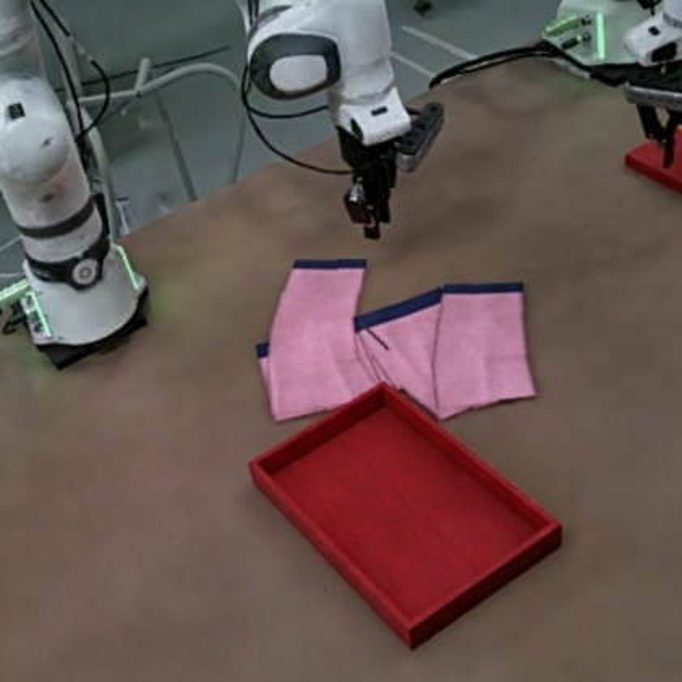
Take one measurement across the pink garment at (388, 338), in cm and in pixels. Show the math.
True size ≈ 34.6 cm
Endpoints: (269, 340), (524, 337)
Size in pixels = sqrt((524 - 269)^2 + (340 - 337)^2) = 255 px
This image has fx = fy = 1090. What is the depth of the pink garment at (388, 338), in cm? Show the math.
Depth = focal length * true size / size in pixels = 1090 * 34.6 / 255 = 147.9 cm
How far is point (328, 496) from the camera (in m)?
1.304
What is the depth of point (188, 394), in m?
1.489
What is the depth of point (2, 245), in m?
3.201
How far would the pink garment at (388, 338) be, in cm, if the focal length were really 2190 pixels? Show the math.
Depth = focal length * true size / size in pixels = 2190 * 34.6 / 255 = 297.2 cm
